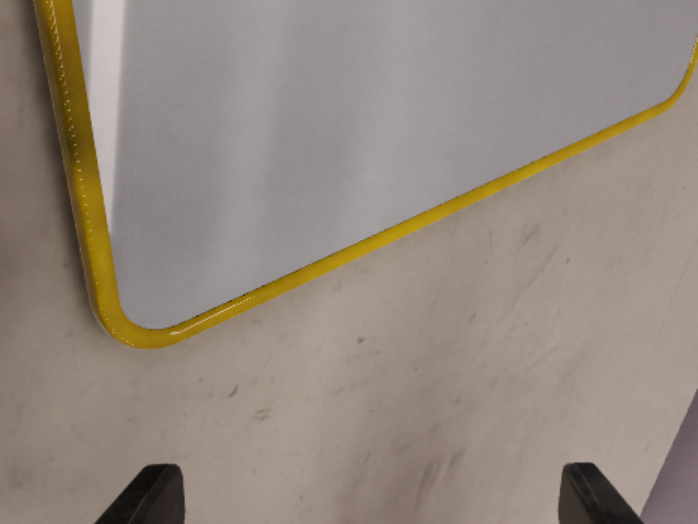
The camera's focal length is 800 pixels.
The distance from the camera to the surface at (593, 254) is 399 mm.
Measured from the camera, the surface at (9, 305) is 188 mm away.
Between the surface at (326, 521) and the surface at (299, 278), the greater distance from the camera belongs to the surface at (326, 521).
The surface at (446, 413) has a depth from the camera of 365 mm.
